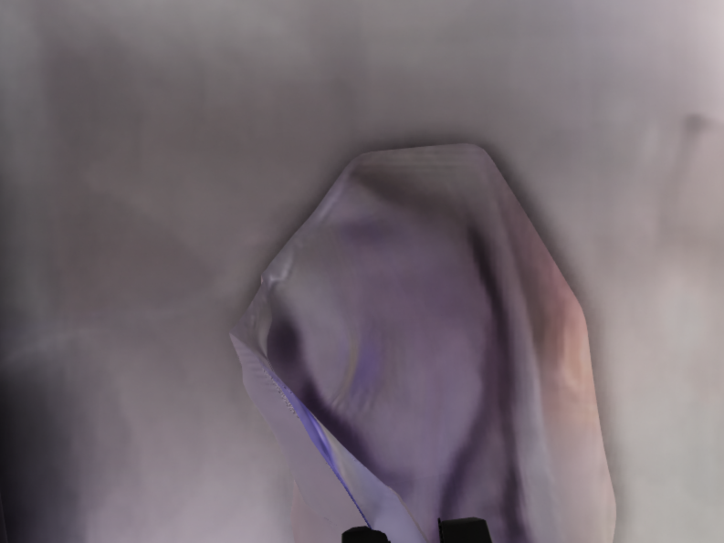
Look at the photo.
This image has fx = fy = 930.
Q1. Estimate the camera's range to point (x=340, y=422). (in centimetres) Roughly is fine. Answer in JSON.
A1. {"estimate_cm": 26}

Q2. How far back from the lens is point (x=78, y=193), in centimetres? Roughly is fine. Answer in JSON.
A2. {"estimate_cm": 27}

Q3. Please compute the straight-line distance between point (x=113, y=386) and point (x=323, y=310). (in centimetres) Roughly is fine. Answer in JSON.
A3. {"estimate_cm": 7}

Q4. Say how far point (x=496, y=167) is from point (x=340, y=422). (in centimetres) Roughly is fine. Answer in JSON.
A4. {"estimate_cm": 8}

Q5. Point (x=78, y=193) to point (x=637, y=496), how far, in centimetres? Roughly is fine. Answer in JSON.
A5. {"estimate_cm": 18}

Q6. What's the depth to point (x=496, y=167), in centimetres? Roughly is fine. Answer in JSON.
A6. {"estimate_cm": 25}

Q7. Could you estimate how far point (x=637, y=496) is from the camera, in centimetres? Roughly is fine. Answer in JSON.
A7. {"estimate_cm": 26}

